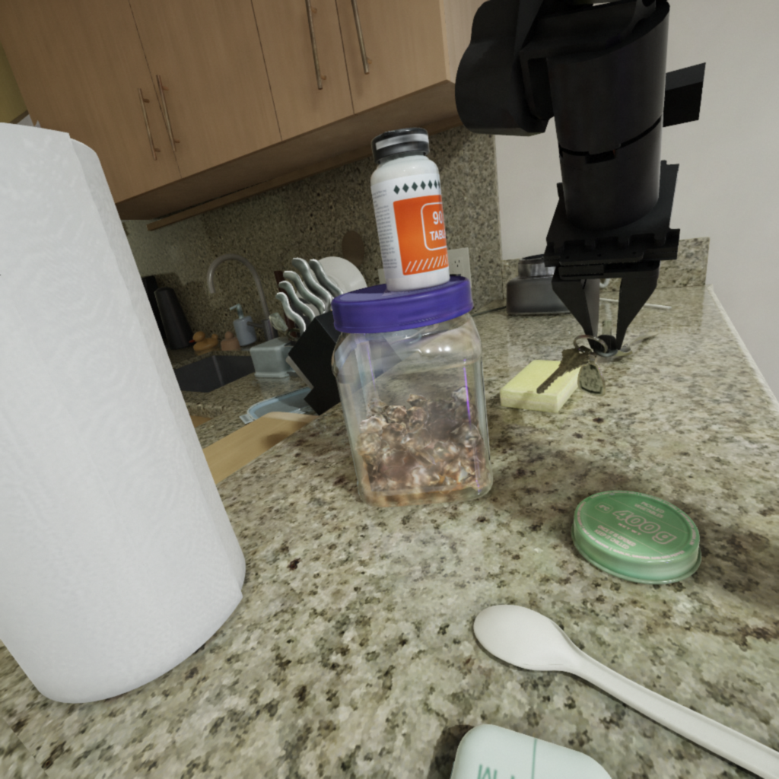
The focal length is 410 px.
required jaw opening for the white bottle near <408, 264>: 5 cm
